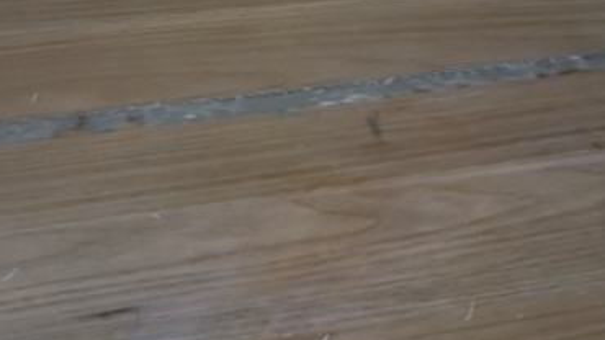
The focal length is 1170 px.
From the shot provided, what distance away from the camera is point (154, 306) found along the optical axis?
45.7 centimetres

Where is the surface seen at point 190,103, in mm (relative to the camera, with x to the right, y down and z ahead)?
(-55, -33, 575)

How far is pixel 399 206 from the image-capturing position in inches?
20.02

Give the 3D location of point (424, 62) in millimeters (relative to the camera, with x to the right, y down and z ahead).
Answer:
(63, -56, 607)

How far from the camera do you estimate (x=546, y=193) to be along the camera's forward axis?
51.6 centimetres

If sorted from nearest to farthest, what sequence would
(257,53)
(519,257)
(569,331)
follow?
(569,331), (519,257), (257,53)

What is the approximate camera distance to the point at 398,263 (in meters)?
0.48

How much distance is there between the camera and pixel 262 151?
542 mm

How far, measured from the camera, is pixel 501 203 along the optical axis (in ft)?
1.68

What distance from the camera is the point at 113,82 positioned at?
1.940 ft

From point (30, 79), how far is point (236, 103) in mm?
109

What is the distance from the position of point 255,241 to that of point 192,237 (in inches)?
1.06

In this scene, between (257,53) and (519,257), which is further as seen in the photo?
(257,53)

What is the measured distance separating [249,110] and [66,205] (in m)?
0.11

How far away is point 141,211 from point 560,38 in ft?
0.84

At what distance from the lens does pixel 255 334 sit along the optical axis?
0.45 metres

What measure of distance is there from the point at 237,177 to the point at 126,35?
14.6cm

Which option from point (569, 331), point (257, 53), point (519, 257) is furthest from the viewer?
point (257, 53)

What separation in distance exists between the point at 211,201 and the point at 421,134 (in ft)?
0.36

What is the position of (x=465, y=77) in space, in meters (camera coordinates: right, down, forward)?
(0.083, -0.047, 0.595)

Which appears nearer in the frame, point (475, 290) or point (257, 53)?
point (475, 290)

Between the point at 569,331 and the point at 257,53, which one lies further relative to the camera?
the point at 257,53

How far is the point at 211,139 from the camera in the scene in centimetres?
55.0
